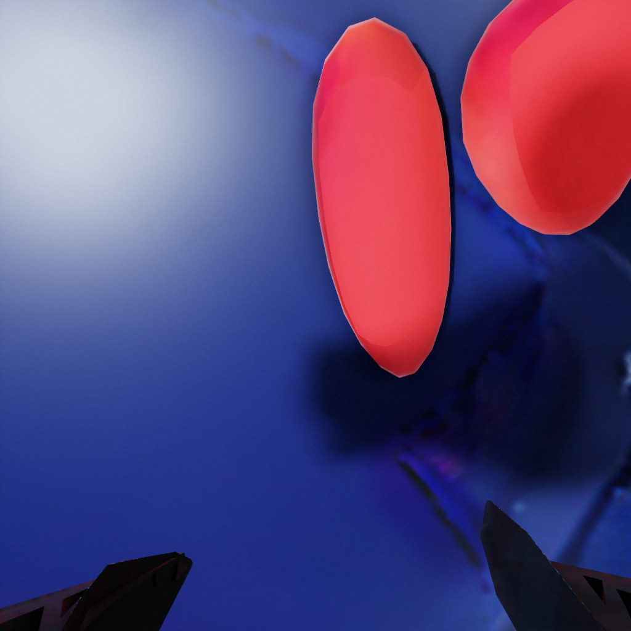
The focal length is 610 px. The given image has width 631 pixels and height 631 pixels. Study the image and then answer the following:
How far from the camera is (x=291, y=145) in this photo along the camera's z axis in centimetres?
19.6

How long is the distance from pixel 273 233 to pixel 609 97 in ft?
0.34

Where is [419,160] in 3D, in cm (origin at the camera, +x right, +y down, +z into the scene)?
(3.0, -4.4, 17.4)

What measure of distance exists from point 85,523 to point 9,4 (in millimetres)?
178

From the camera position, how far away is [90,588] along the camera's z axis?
0.09m

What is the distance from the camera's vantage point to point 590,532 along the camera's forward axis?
0.24 meters

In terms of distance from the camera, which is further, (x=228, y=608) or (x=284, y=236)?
(x=228, y=608)

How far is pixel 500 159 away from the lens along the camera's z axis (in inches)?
7.04

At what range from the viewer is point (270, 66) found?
0.620 feet

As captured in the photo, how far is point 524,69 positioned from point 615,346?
11.0 cm

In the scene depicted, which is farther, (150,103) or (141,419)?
(141,419)

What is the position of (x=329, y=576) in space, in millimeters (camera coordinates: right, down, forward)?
(6, 103, 242)

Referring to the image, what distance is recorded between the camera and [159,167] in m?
0.20

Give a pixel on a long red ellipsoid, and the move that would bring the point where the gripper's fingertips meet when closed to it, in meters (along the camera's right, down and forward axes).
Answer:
(393, 273), offset (0.020, -0.058, 0.062)

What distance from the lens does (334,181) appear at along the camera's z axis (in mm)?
174

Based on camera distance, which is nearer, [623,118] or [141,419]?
[623,118]

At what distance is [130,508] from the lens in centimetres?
23.0

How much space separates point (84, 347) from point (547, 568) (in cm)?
16.8
